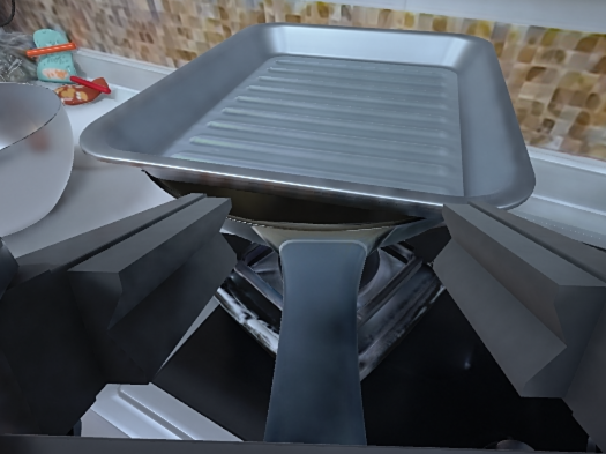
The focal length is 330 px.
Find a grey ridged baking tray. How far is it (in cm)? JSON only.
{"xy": [376, 86], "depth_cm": 35.4}
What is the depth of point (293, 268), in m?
0.179
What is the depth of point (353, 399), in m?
0.113
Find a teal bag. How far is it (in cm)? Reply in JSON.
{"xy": [50, 68], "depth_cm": 80.3}
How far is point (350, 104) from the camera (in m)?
0.322
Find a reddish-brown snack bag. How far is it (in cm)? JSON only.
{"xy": [90, 92], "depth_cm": 74.2}
